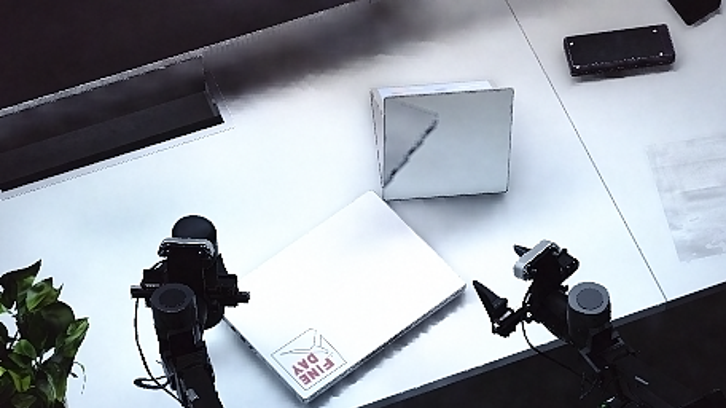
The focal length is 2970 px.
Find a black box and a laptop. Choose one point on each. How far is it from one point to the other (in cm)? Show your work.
Black box: at (612, 53), depth ≈ 474.0 cm
Laptop: at (320, 281), depth ≈ 450.2 cm
Gap across the image ≈ 58.7 cm
Depth gap = 474.0 - 450.2 = 23.8 cm
Straight-line distance = sqrt(gap across the image^2 + depth gap^2) = sqrt(58.7^2 + 23.8^2) = 63.3 cm
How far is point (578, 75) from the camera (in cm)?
474.7
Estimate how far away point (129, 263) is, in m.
4.536
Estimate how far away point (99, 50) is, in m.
4.622
